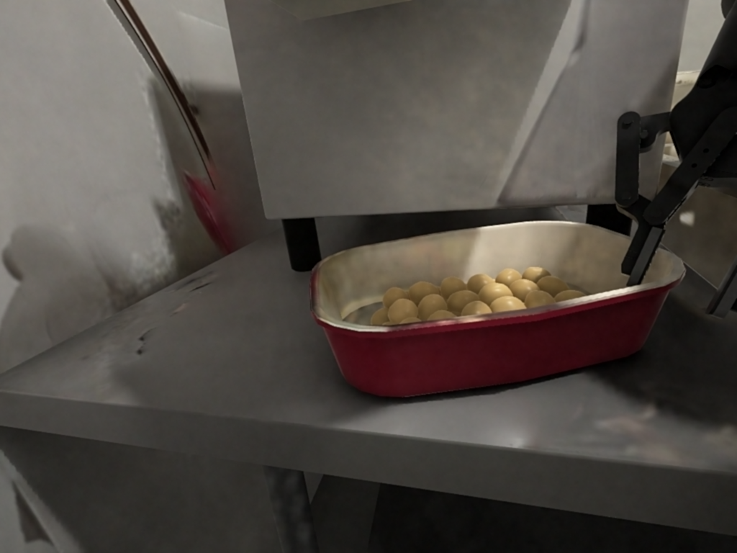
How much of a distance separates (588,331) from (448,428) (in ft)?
0.336

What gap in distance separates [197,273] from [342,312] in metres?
0.287

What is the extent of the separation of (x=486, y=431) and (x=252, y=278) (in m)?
0.355

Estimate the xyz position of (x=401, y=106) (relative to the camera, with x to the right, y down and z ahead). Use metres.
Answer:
(0.031, -0.161, 0.359)

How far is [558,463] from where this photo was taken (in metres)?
0.195

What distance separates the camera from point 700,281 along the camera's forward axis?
1.120ft

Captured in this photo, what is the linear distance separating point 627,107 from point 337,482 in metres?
1.117

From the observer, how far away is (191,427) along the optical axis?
0.263 metres

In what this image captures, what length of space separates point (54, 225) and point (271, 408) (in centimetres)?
33.8

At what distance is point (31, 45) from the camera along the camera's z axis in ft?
1.247

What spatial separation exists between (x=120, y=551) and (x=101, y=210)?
0.422 metres

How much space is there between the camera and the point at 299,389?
0.265 metres

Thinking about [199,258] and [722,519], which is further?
[199,258]

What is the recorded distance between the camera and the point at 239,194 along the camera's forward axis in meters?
0.718

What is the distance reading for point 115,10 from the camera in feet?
1.541

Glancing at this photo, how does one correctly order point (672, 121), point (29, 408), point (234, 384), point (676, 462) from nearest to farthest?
point (676, 462)
point (672, 121)
point (234, 384)
point (29, 408)

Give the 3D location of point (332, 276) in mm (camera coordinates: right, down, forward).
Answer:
(-31, 0, 328)

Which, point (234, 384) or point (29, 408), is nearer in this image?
point (234, 384)

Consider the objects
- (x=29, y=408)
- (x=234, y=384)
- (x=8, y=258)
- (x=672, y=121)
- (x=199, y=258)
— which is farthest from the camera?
(x=199, y=258)

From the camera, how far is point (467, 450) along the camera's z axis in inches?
8.17

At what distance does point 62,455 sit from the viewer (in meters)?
0.408

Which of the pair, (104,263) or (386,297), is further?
(104,263)

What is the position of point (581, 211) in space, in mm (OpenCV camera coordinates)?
(330, -101, 588)
